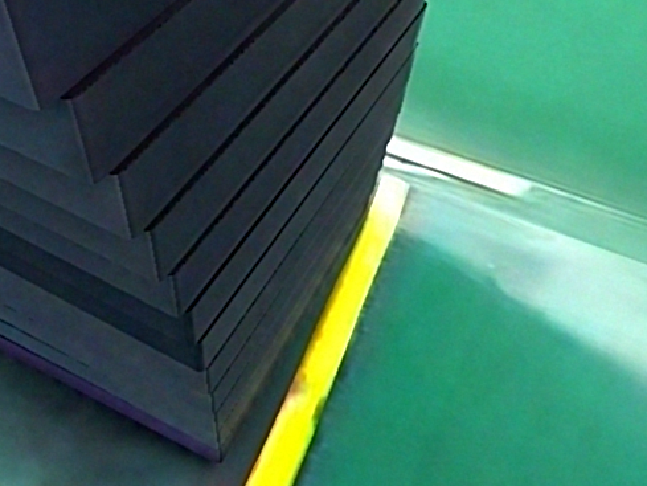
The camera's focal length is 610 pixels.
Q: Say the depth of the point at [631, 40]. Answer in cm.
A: approx. 59.3 cm
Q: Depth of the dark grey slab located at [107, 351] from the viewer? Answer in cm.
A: approx. 25.0 cm
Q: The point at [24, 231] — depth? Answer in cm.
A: approx. 18.7 cm
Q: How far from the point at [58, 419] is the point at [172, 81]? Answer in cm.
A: approx. 23.6 cm
